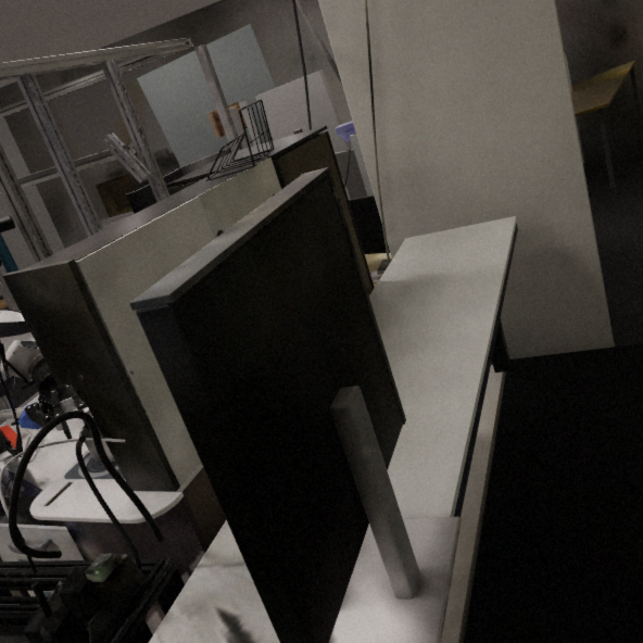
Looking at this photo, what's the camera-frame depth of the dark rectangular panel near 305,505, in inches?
approx. 22.3 inches

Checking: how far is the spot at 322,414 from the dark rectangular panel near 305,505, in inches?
approx. 3.6 inches

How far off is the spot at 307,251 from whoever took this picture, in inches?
approx. 25.7 inches

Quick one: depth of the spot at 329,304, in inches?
approx. 26.9 inches

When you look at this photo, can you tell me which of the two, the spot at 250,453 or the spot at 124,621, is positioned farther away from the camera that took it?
the spot at 124,621

